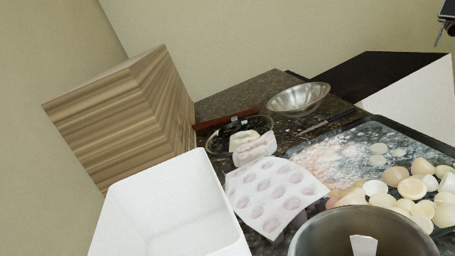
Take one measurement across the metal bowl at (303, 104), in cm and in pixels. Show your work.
Actual size ~ 21.4 cm
Edge pixels: (270, 110), (329, 91)
Size in the image = sqrt((329 - 270)**2 + (110 - 91)**2) = 62 px
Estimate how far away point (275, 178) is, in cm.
68.1
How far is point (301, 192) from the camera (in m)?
0.621
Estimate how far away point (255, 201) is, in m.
0.653
